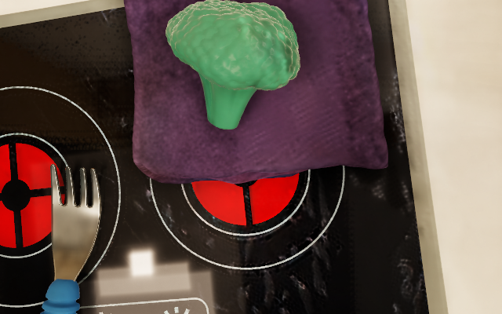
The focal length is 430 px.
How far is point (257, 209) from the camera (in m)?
0.199
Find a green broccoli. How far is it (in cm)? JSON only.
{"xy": [249, 56], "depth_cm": 13.9}
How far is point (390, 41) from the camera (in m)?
0.195
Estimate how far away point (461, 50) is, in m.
0.195
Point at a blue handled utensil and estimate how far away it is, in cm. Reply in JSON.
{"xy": [78, 224], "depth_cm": 20.7}
